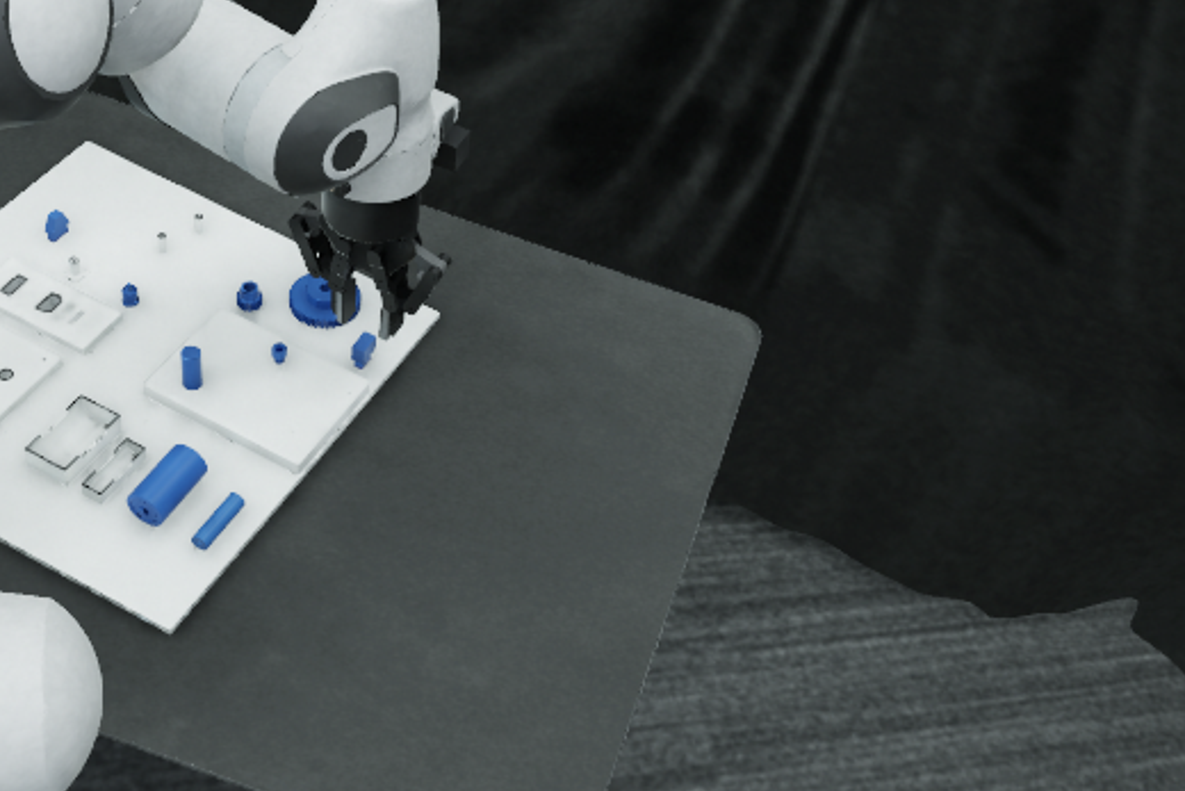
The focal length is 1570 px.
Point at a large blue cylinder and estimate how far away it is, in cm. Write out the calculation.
Position in the image: (149, 500)
Edges: (138, 517), (197, 451)
Span in the image = sqrt((197 - 138)^2 + (517 - 451)^2) = 89 px
True span: about 6.6 cm
Depth = focal length * true span / span in the image = 1570 * 6.6 / 89 = 116.4 cm
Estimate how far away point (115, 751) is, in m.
1.860
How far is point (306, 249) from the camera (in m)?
1.263
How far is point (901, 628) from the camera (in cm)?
218.2
